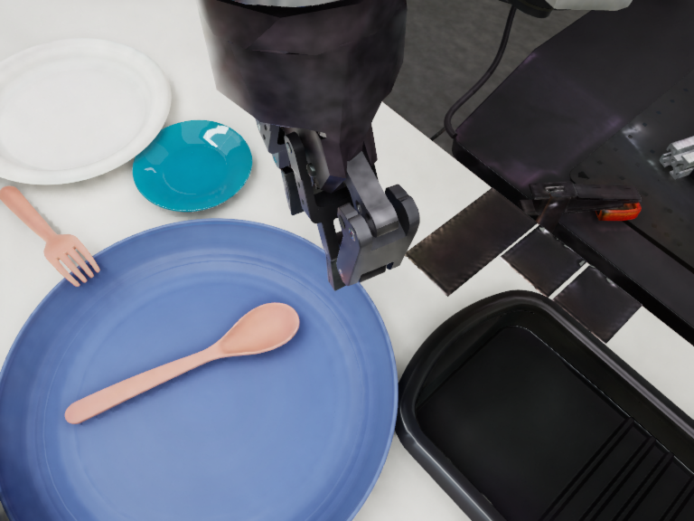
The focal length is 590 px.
Is the camera more than 1000mm away from the small teal plate located at (181, 184)? (yes/no)
No

Report the point-to-point distance between the white plate located at (102, 108) and the small teal plate located at (181, 184). (in mm)
118

Hey, which is nearer the camera, the white plate located at (102, 108) or the pink spoon located at (265, 326)?
pink spoon

Work out whether the pink fork located at (16, 202) or point (130, 383) is the more distant one.
pink fork located at (16, 202)

Point (516, 83) nearer to the lens than point (591, 355)? (yes/no)
No

